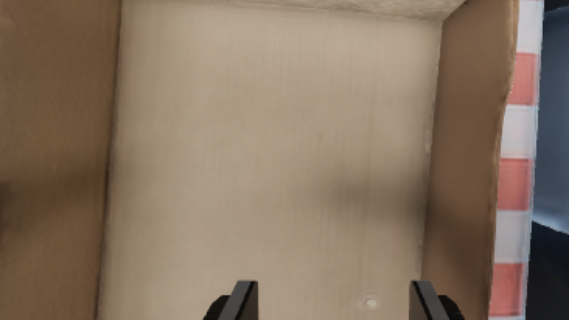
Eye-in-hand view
What's the approach-axis offset to the spot at pixel column 285, row 295 from the fingertips? Measure in inches.

About 5.5 inches

Looking at the image, is the spot at pixel column 285, row 295 situated on the gripper's left or right?

Left

